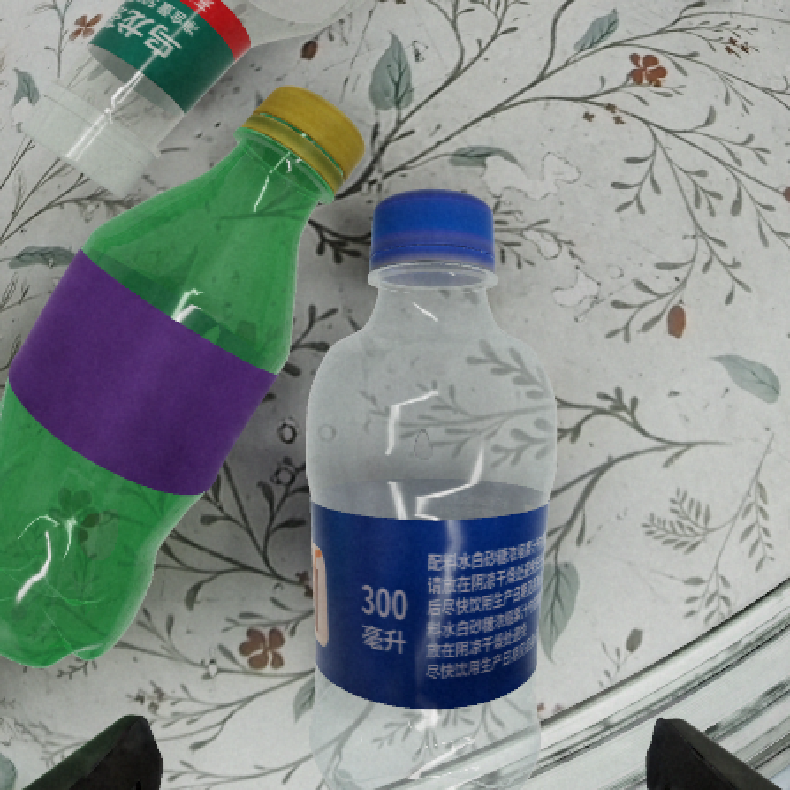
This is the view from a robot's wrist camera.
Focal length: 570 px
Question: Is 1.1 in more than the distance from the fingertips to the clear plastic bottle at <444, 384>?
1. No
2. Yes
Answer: 1

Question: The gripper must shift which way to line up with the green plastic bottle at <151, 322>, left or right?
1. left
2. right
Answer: 1

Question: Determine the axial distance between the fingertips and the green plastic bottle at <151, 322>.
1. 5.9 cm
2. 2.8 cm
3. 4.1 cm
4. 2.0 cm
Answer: 3

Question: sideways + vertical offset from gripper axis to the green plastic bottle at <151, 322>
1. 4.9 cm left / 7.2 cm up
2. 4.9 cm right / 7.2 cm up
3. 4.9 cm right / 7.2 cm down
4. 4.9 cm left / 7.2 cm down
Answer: 1

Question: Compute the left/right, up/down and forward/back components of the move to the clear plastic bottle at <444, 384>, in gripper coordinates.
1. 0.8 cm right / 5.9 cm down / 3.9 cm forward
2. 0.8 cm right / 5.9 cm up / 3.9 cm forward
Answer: 2

